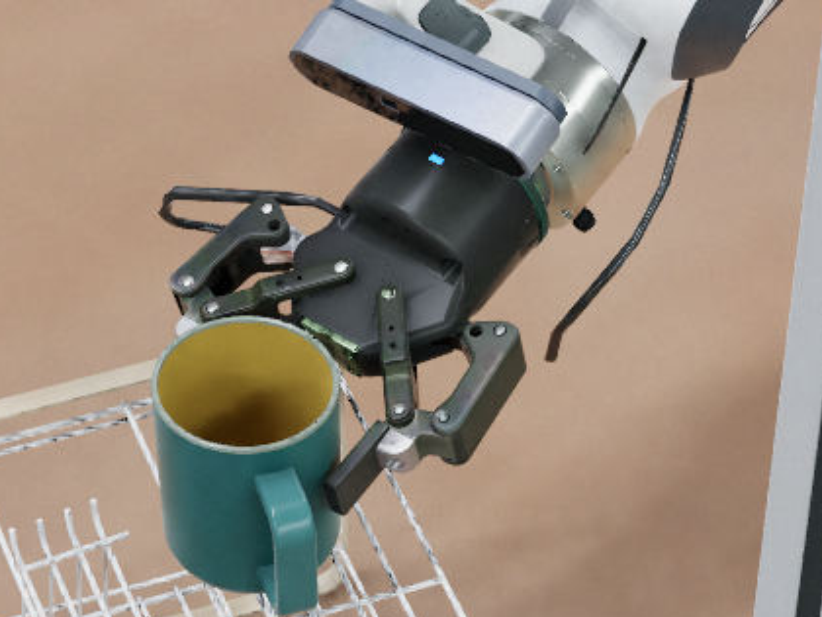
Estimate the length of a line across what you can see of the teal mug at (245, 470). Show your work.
Physical size ≈ 11.6 cm
Edge pixels: (245, 315), (245, 593)
Size in pixels = 593 - 315 = 278 px
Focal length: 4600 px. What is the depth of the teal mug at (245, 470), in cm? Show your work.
Distance from the camera = focal length × physical size / size in pixels = 4600 × 11.6 / 278 = 191.9 cm
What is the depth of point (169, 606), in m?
2.145
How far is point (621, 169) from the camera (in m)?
2.354
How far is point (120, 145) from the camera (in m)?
2.372
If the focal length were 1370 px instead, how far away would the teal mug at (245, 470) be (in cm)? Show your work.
Distance from the camera = focal length × physical size / size in pixels = 1370 × 11.6 / 278 = 57.2 cm
